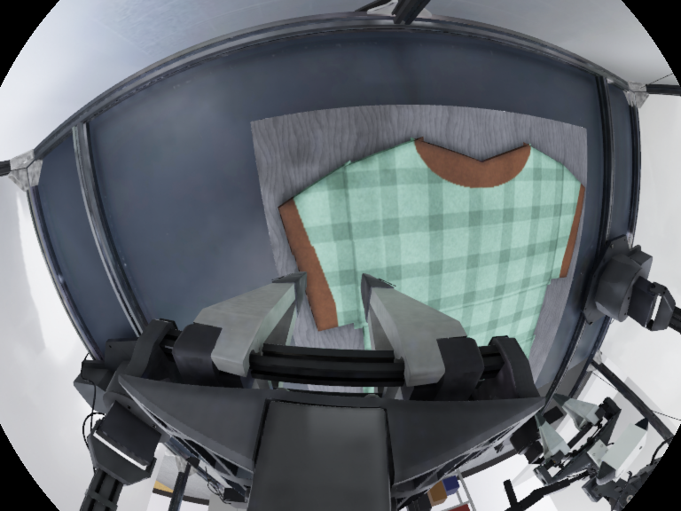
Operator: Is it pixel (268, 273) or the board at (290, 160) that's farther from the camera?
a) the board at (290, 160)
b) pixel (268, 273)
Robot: b
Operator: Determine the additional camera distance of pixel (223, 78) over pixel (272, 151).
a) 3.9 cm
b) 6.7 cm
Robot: a
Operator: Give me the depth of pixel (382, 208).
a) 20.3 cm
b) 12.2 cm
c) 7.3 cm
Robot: a
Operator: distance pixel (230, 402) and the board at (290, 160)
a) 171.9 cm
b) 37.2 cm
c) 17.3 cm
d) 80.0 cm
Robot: c
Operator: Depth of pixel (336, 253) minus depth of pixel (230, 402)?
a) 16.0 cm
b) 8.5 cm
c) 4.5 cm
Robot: a
